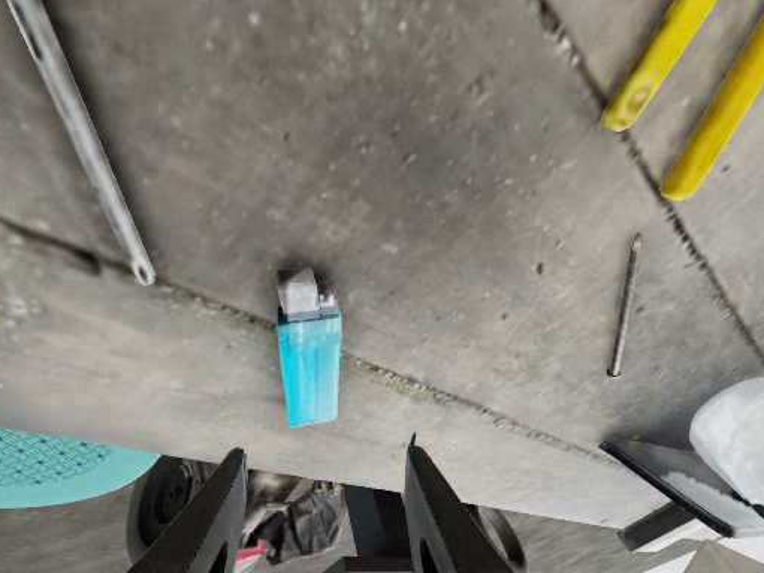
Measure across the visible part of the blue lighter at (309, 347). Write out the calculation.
Physical size: about 2.3 cm
Opposite edges: (279, 347), (340, 347)
Apparent size = 340 - 279 = 61 px
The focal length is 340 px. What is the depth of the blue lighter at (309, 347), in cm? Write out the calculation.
Distance = focal length * physical size / apparent size = 340 * 2.3 / 61 = 12.8 cm
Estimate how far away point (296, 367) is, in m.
0.13
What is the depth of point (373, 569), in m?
0.32
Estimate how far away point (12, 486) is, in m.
0.37
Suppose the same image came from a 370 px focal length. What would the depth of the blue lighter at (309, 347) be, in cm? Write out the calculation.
Distance = focal length * physical size / apparent size = 370 * 2.3 / 61 = 14.0 cm
